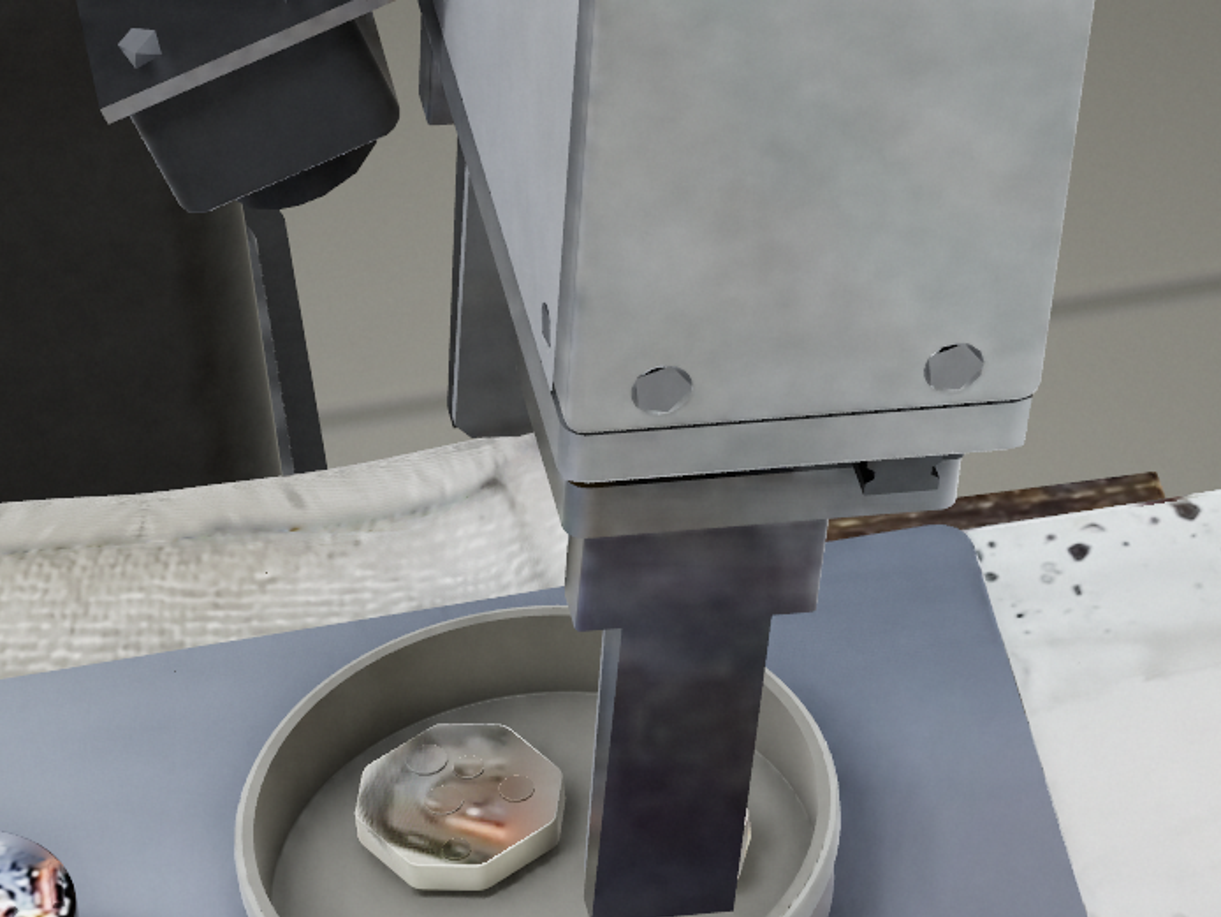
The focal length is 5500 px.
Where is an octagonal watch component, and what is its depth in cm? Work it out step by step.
Pixel: (451, 824)
Edges: (355, 806), (564, 806)
Apparent size = 564 − 355 = 209 px
Actual size ≈ 2.4 cm
Depth = focal length × actual size / apparent size = 5500 × 2.4 / 209 = 63.2 cm
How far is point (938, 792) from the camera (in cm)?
63.8
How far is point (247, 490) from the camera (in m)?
0.750
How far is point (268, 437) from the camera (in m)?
0.980
